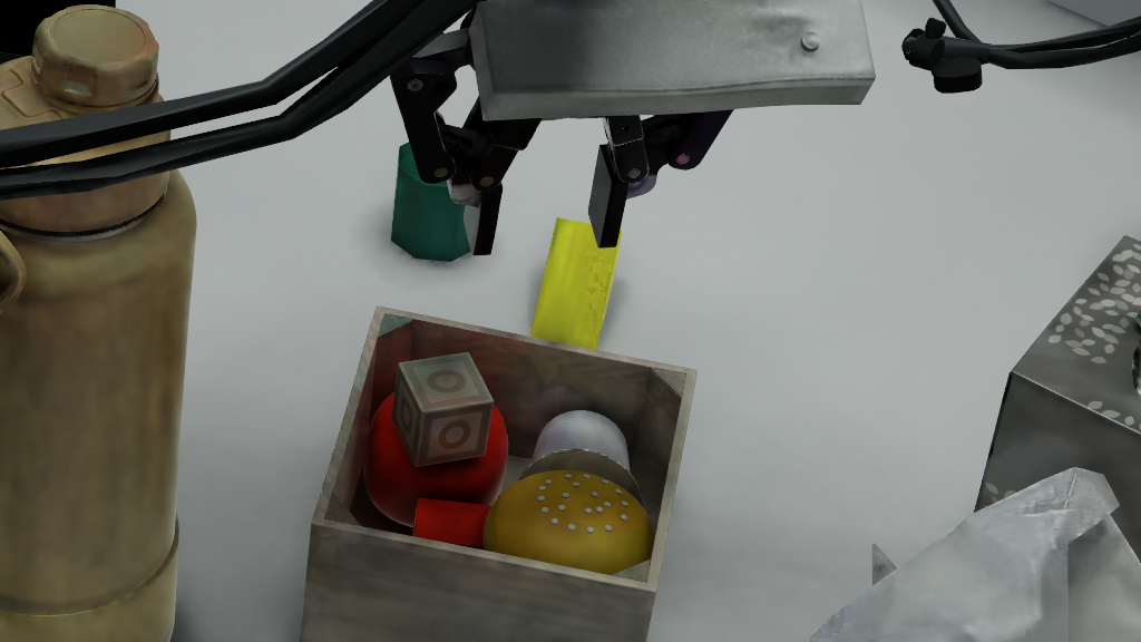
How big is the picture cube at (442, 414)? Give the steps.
Real size: about 4.0 cm
Endpoints: (433, 357), (451, 461)
Apparent size = sqrt((451 - 433)^2 + (461 - 357)^2) = 106 px
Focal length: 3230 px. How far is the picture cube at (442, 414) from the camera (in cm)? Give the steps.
Depth = focal length * real size / apparent size = 3230 * 4.0 / 106 = 121.9 cm
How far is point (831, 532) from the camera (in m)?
1.30
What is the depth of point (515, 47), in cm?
106.2
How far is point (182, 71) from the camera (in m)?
1.49
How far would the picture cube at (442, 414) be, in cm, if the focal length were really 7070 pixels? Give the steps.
Depth = focal length * real size / apparent size = 7070 * 4.0 / 106 = 266.8 cm
